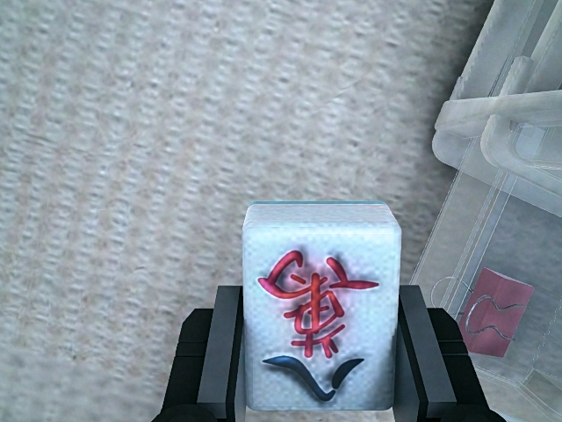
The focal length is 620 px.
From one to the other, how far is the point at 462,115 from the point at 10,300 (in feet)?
0.615

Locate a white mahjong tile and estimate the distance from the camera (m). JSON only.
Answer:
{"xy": [327, 277], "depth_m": 0.126}

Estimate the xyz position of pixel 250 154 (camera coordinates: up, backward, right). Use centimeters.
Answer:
(2.2, -24.5, -1.2)

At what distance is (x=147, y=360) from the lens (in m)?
0.254

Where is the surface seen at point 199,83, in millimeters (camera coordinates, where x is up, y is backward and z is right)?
(49, -242, -32)

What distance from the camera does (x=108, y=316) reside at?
0.251 meters

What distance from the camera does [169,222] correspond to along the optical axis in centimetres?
24.8

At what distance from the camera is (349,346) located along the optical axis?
0.129m

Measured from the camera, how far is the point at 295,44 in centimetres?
24.0

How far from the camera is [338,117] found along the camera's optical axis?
244 mm

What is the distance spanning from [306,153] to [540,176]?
9.5 cm

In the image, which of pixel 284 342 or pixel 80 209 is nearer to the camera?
pixel 284 342

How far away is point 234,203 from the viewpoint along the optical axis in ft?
0.812

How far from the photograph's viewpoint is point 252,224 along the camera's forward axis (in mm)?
124

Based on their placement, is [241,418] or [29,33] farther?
[29,33]

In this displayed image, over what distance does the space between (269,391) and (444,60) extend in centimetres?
16.0

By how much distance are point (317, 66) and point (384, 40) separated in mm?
28
